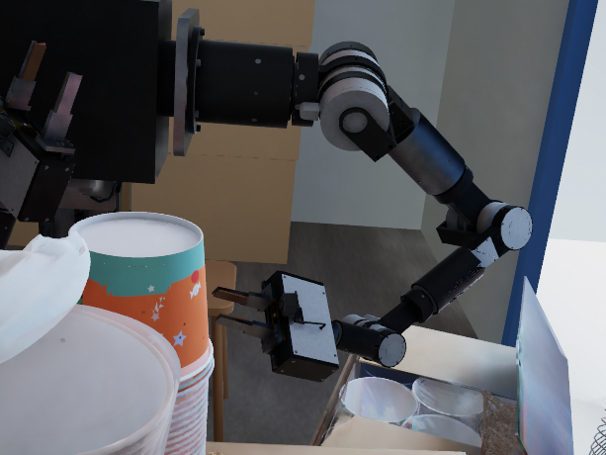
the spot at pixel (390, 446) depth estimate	1.44 metres.
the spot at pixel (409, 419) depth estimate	1.54 metres.
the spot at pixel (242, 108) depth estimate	1.10 metres.
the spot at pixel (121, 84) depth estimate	1.05 metres.
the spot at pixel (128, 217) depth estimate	0.85 metres.
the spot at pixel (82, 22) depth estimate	1.02 metres.
